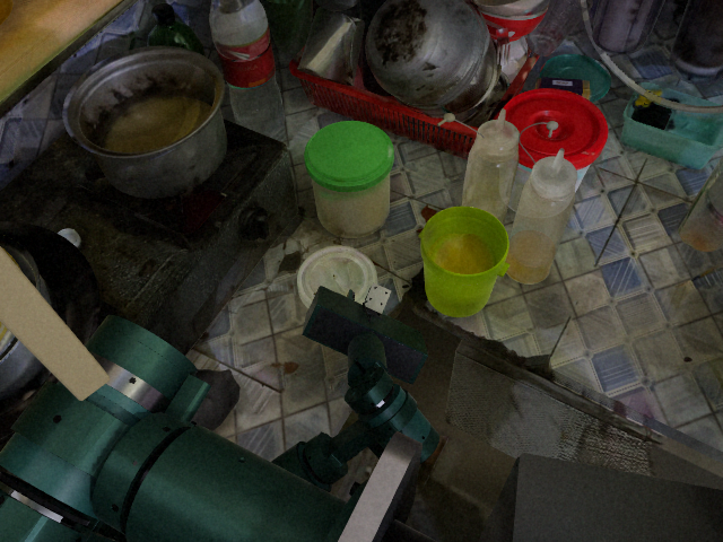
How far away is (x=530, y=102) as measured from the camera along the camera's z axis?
105.2 cm

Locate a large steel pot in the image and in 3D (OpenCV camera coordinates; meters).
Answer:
(154, 132), at (-0.297, -0.199, 0.953)

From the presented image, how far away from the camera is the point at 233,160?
105.6cm

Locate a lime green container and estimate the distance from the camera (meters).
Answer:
(464, 287), 0.926 meters

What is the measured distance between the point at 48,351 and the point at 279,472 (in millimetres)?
153

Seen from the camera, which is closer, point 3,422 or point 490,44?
point 3,422

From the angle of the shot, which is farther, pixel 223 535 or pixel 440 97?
pixel 440 97

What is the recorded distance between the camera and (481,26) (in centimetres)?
104.2

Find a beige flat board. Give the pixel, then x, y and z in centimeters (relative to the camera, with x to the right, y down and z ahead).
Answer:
(70, 361), at (-15.0, 4.7, 34.2)

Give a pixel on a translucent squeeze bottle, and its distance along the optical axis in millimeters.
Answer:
(540, 239), 947 millimeters

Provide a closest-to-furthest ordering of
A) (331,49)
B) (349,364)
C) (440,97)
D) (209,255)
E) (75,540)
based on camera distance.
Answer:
(75,540) → (349,364) → (209,255) → (440,97) → (331,49)

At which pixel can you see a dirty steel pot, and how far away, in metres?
[443, 44], 0.998 metres

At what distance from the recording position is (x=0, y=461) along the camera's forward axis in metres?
0.40

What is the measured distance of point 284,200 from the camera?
41.19 inches

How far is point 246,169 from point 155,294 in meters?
0.29

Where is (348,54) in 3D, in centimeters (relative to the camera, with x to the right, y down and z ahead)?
(-2.3, -37.5, 115.2)

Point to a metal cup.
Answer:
[325, 57]

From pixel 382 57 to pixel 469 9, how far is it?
0.15 meters

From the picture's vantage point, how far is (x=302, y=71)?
116.6 centimetres

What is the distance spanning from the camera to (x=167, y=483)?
38.2cm

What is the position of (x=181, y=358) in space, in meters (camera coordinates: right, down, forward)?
(-0.121, 0.059, 0.447)

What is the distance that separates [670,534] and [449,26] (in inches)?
33.35

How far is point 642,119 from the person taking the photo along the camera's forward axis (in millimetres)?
1161
